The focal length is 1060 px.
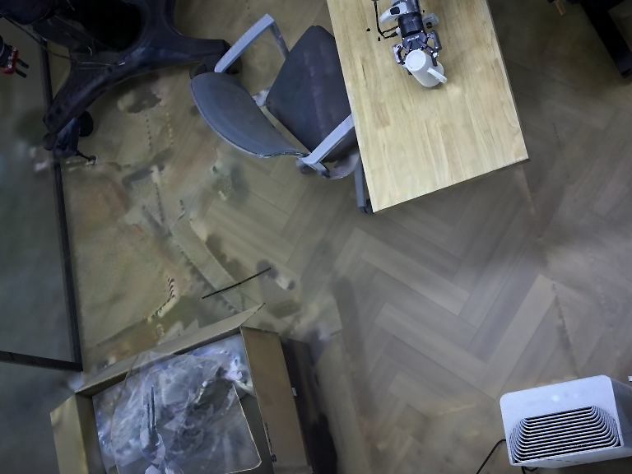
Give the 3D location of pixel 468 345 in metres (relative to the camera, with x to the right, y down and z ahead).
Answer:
(0.547, 0.388, 3.783)

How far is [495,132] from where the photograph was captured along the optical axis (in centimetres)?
317.1

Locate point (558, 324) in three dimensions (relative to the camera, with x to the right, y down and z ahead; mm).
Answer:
(838, 303, 3651)

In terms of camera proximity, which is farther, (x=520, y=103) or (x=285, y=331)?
(x=285, y=331)

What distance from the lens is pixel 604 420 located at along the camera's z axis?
3.028 m

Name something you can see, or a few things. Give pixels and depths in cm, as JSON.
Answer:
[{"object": "white mug", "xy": [432, 75], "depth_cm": 322.2}, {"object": "office chair", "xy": [311, 111], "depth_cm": 374.2}]

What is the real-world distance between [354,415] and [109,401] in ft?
2.974

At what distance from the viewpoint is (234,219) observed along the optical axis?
435.4cm

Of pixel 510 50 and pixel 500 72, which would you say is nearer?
pixel 500 72

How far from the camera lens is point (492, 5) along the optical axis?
13.188 ft

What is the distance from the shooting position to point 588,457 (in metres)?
3.239

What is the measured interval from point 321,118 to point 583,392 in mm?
1323

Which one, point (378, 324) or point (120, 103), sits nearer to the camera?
point (378, 324)

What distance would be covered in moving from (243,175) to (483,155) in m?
1.449

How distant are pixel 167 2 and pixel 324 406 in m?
1.822

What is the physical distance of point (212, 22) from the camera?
4620 mm

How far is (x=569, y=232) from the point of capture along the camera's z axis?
12.143 feet

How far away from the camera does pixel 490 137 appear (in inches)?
125.06
